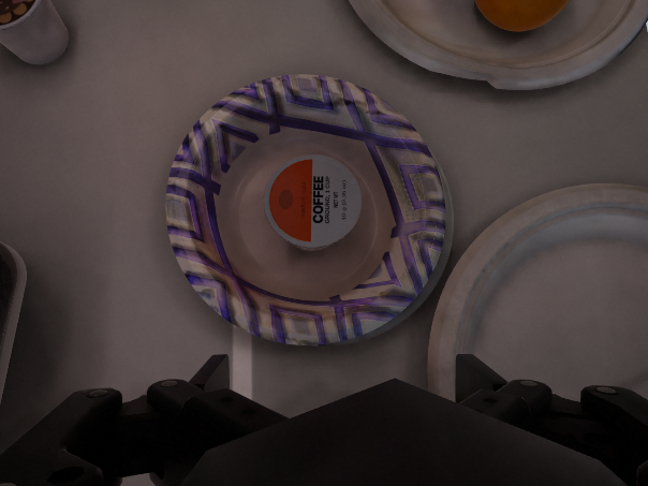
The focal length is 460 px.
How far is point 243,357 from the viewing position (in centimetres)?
26.2

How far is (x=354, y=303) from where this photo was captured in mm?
244

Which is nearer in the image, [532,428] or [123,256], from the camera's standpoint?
[532,428]

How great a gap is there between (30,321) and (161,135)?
0.437 ft

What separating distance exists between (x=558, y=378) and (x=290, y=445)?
261 millimetres

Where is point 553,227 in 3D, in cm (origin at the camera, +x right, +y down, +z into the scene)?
(13.4, -0.9, 27.1)

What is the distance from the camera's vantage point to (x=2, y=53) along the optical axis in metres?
0.298

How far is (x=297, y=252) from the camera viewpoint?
0.895ft

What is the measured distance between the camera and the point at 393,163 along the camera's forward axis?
264 mm

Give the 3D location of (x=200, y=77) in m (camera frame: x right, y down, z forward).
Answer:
(-0.081, -0.107, 0.299)

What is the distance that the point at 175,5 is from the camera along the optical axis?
0.310m

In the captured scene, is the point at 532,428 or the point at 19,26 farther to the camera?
the point at 19,26

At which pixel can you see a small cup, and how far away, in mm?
(304, 212), 231 mm

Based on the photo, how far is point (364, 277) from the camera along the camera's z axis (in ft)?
0.873

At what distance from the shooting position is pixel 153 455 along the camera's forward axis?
4.78 inches

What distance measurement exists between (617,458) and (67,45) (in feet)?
1.161

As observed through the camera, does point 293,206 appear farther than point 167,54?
No

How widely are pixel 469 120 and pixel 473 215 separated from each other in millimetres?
63
